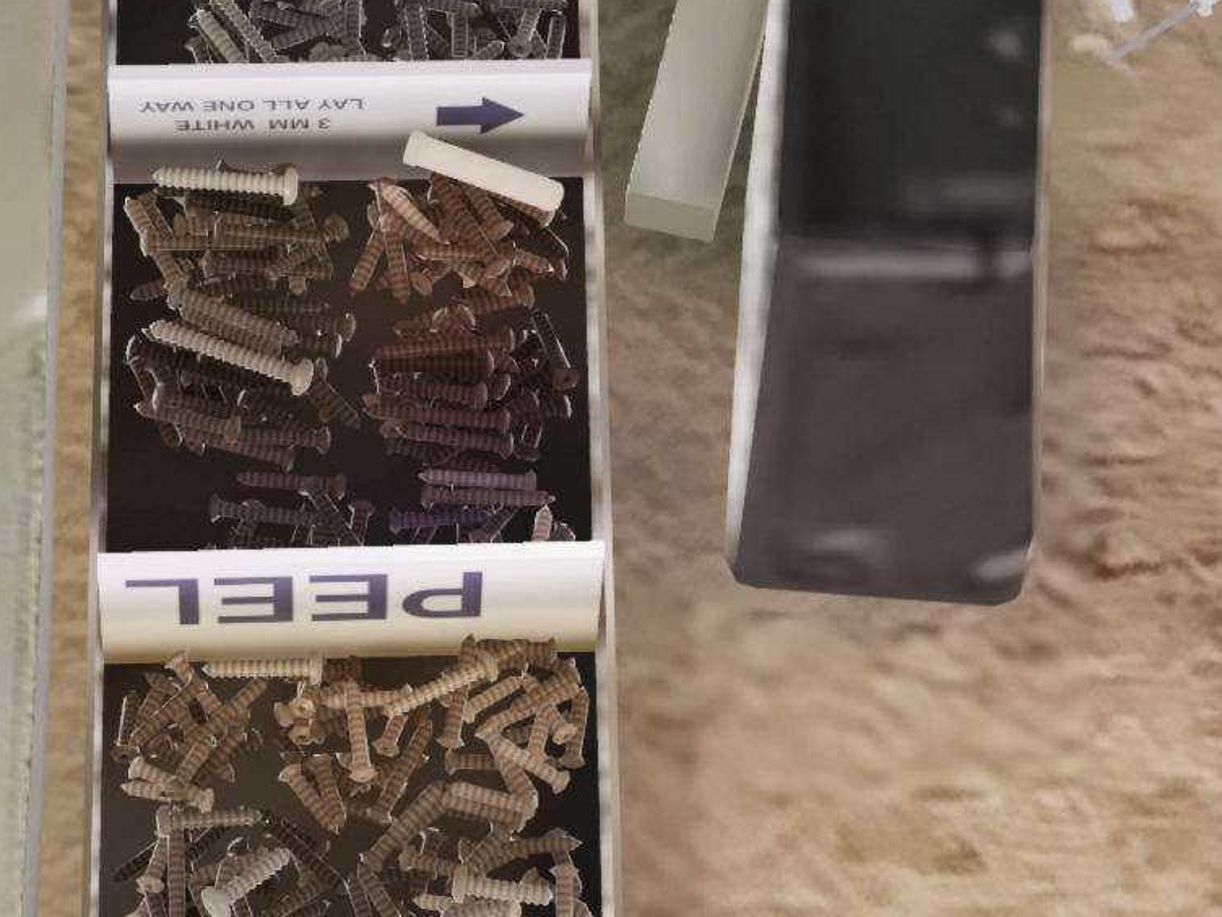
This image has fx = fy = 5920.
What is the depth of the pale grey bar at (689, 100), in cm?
119.7
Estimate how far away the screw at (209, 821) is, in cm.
114.8
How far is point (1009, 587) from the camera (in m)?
1.16
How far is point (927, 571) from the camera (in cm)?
115.4
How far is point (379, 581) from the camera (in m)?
1.13
